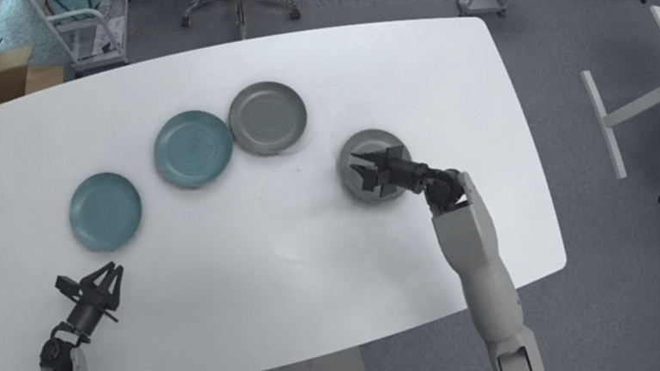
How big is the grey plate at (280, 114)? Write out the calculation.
True span ≈ 18.1 cm
Edge pixels: (229, 117), (306, 117)
Span in the image = 306 - 229 = 77 px
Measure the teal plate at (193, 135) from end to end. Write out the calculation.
True span ≈ 18.5 cm
Edge pixels: (154, 149), (233, 149)
Span in the image = 233 - 154 = 79 px
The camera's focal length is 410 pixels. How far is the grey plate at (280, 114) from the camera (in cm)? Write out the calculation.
Distance from the camera = focal length * true span / span in the image = 410 * 18.1 / 77 = 96.4 cm
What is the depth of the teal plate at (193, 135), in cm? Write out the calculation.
Distance from the camera = focal length * true span / span in the image = 410 * 18.5 / 79 = 96.0 cm
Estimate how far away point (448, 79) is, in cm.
104.9
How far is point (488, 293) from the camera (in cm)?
69.1
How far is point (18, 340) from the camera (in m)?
0.80
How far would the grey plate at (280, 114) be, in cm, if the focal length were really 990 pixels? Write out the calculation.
Distance from the camera = focal length * true span / span in the image = 990 * 18.1 / 77 = 232.7 cm
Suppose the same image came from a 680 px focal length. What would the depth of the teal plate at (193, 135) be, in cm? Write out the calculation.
Distance from the camera = focal length * true span / span in the image = 680 * 18.5 / 79 = 159.2 cm
